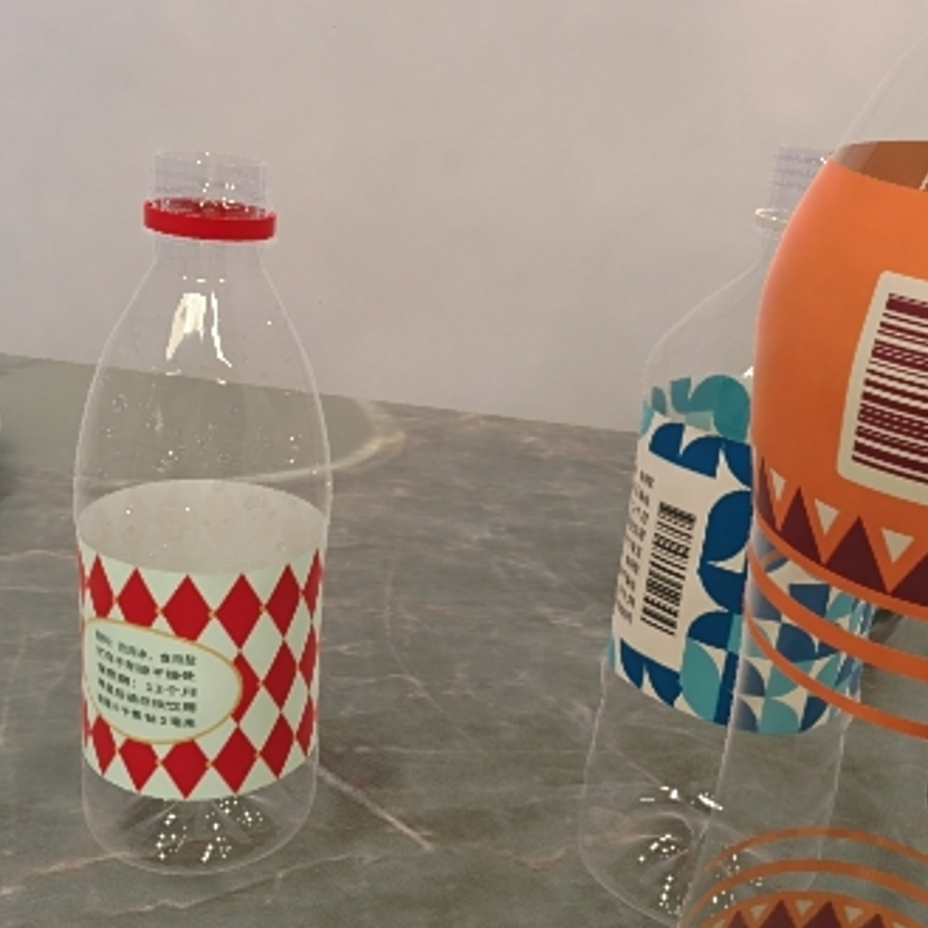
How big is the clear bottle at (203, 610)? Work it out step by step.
Physical size ≈ 16.9 cm
Edge pixels: (203, 152), (203, 873)
Size in the image = 873 − 152 = 721 px
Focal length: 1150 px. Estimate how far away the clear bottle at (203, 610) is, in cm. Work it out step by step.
Distance from the camera = focal length × physical size / size in the image = 1150 × 16.9 / 721 = 27.0 cm
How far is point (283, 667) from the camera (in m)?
0.28
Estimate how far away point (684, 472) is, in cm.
25.4
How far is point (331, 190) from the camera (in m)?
0.68
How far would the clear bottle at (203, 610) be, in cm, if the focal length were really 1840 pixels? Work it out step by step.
Distance from the camera = focal length × physical size / size in the image = 1840 × 16.9 / 721 = 43.1 cm
